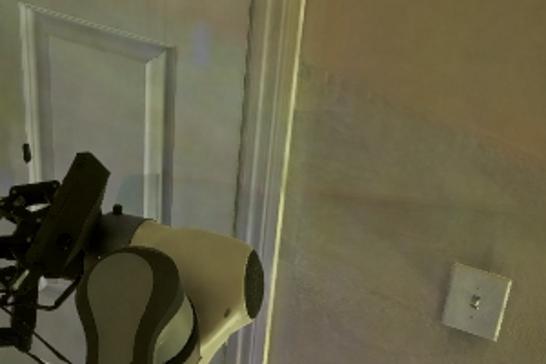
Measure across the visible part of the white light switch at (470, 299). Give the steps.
Physical size ≈ 7.8 cm
Edge pixels: (448, 294), (504, 308)
Size in the image = √((504 - 448)² + (308 - 294)²) = 58 px
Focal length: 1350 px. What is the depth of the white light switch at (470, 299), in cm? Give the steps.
Distance = focal length · physical size / size in the image = 1350 · 7.8 / 58 = 181.6 cm
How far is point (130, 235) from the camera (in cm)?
137.3
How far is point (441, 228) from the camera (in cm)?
185.3
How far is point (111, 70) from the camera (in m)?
1.951
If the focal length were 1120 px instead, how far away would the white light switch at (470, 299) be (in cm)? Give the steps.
Distance = focal length · physical size / size in the image = 1120 · 7.8 / 58 = 150.6 cm
